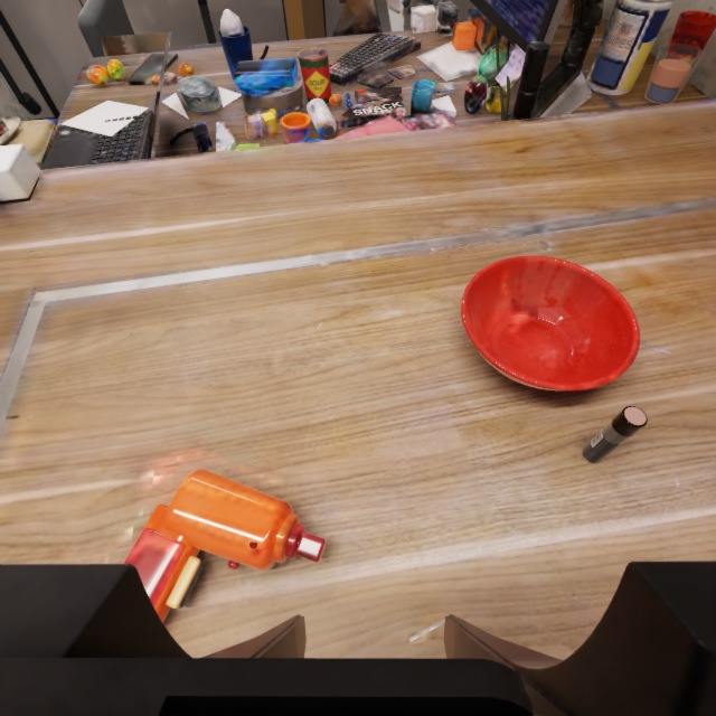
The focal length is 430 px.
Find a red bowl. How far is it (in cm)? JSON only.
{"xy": [557, 336], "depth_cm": 45.7}
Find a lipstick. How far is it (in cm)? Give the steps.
Location: (627, 424)
Edges: (618, 432), (641, 409)
Apparent size = sqrt((641 - 618)**2 + (432 - 409)**2) = 33 px
True size ~ 2.4 cm
Distance = focal length * true size / apparent size = 430 * 2.4 / 33 = 31.3 cm
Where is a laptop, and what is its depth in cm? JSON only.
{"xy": [71, 152], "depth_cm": 86.9}
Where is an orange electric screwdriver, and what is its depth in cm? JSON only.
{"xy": [196, 517], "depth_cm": 31.6}
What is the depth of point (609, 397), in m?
0.42
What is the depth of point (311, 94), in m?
0.98
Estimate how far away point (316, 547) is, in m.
0.32
